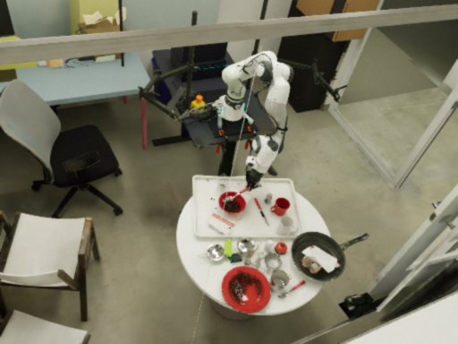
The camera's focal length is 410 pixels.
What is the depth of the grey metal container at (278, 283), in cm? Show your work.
Physical size ≈ 10.8 cm
Opposite edges: (272, 288), (284, 272)
Size in pixels = √((284 − 272)² + (288 − 272)²) = 20 px
Depth = focal length × physical size ÷ size in pixels = 410 × 10.8 ÷ 20 = 221.4 cm
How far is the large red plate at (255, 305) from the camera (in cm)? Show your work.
Physical size ≈ 26.0 cm
Opposite edges: (221, 289), (271, 289)
Size in pixels = 271 − 221 = 50 px
Depth = focal length × physical size ÷ size in pixels = 410 × 26.0 ÷ 50 = 213.2 cm
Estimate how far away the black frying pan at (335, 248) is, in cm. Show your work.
Physical size ≈ 25.9 cm
Opposite edges: (328, 281), (329, 236)
Size in pixels = √((329 − 328)² + (281 − 236)²) = 45 px
Depth = focal length × physical size ÷ size in pixels = 410 × 25.9 ÷ 45 = 236.0 cm
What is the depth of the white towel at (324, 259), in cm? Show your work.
Physical size ≈ 17.3 cm
Opposite edges: (308, 247), (334, 267)
Size in pixels = √((334 − 308)² + (267 − 247)²) = 33 px
Depth = focal length × physical size ÷ size in pixels = 410 × 17.3 ÷ 33 = 214.9 cm
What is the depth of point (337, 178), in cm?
379.9
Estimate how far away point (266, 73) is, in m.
2.119
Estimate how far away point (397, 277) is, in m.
2.874
